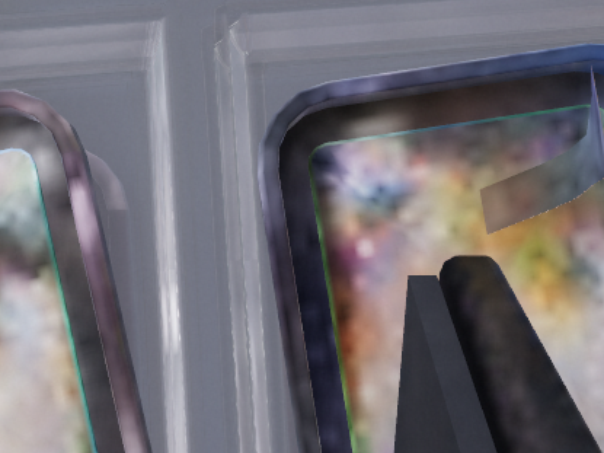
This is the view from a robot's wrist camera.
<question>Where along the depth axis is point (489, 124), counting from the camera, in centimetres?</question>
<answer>11.2 centimetres</answer>
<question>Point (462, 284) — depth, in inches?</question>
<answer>3.1 inches</answer>
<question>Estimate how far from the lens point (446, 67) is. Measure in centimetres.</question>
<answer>10.6 centimetres</answer>
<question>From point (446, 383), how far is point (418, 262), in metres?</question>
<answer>0.042 metres</answer>
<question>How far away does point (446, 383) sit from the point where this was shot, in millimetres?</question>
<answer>70 millimetres</answer>
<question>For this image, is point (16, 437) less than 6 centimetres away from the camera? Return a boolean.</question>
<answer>False</answer>
